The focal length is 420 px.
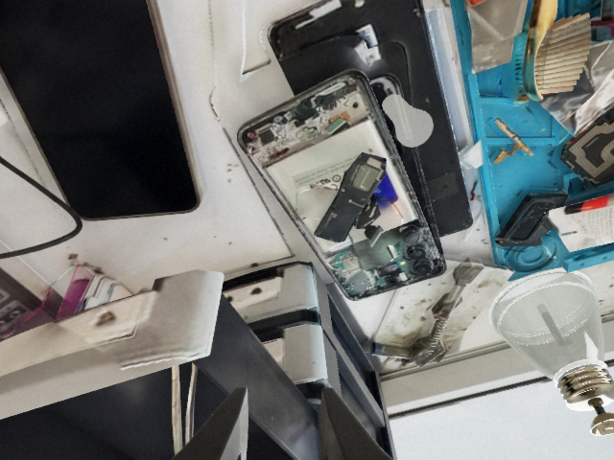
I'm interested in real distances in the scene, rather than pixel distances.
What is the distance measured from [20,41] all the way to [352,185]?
176mm

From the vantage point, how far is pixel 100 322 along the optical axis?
0.143 meters

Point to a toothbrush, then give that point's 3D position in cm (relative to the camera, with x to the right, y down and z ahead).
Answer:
(554, 63), at (12.0, -8.1, 20.7)

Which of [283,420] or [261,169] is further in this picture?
[261,169]

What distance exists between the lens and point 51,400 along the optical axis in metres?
0.140

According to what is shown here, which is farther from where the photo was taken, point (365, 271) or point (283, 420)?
point (365, 271)

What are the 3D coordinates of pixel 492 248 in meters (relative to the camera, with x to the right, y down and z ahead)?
(0.132, 0.013, 0.303)

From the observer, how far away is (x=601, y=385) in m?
0.274

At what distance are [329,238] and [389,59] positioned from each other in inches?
4.36

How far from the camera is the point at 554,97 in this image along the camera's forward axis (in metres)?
0.227

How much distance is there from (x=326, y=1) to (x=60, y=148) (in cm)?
15.6

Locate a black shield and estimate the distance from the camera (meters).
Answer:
(596, 161), 0.255 meters

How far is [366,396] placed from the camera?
32.0 centimetres

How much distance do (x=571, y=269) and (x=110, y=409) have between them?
0.313 meters

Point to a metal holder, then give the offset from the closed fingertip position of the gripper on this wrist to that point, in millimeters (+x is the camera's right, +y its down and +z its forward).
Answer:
[443, 305], offset (109, 11, 213)

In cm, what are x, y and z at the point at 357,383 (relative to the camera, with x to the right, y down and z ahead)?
(3.6, 11.0, 30.5)

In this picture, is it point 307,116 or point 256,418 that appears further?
point 307,116

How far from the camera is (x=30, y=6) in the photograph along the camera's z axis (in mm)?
183

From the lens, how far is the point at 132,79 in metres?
0.205

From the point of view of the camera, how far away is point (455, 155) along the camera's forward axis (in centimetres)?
24.9
